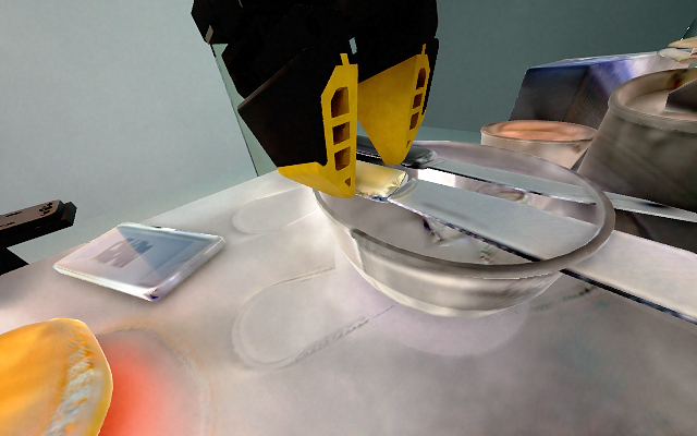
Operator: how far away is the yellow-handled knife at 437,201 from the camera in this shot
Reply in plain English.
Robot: I'd estimate 12.1 cm.
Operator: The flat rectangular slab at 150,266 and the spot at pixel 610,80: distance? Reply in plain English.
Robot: I get 61.7 cm.
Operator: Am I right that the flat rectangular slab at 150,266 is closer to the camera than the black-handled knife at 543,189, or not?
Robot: no
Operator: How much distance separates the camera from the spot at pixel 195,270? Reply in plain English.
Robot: It's 20.8 cm away.
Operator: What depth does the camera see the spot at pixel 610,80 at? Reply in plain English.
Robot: Close to 28.9 cm.
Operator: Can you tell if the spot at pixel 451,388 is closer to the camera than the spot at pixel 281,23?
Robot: no
